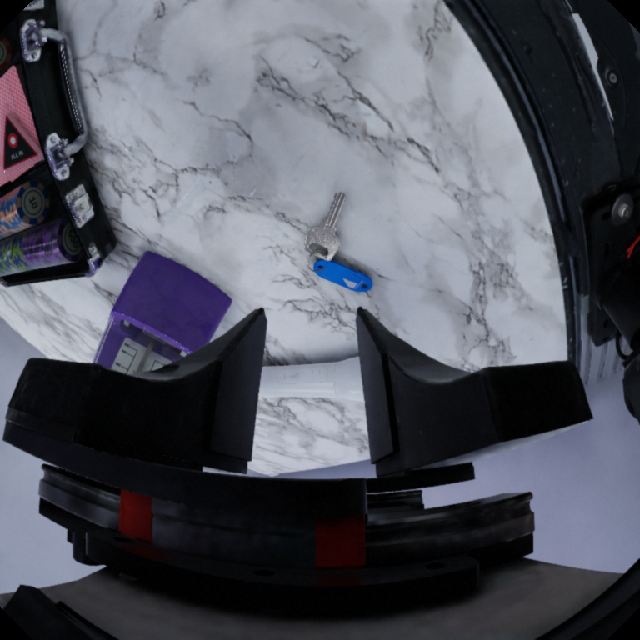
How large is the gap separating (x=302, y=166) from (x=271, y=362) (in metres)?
0.214

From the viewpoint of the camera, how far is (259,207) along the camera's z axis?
19.2cm

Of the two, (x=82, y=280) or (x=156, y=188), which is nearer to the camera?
(x=156, y=188)

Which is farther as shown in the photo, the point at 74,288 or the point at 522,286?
the point at 74,288

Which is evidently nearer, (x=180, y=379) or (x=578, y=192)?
(x=180, y=379)

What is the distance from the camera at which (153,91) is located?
12.9 centimetres

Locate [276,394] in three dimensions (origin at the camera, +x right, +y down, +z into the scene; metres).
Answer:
(-0.045, 0.077, 0.299)

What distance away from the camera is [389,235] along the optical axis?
0.202 metres

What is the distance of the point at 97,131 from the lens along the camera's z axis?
143 millimetres

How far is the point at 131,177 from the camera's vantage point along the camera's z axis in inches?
6.81

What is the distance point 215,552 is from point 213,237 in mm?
219

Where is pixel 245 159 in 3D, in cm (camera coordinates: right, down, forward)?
(-4.8, -10.3, 16.8)

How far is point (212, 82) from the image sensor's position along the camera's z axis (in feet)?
0.425

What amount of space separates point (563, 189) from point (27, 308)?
2.131 feet

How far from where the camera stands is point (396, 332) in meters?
0.272

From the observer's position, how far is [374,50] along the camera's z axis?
0.114m

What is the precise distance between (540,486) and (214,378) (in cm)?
51.0
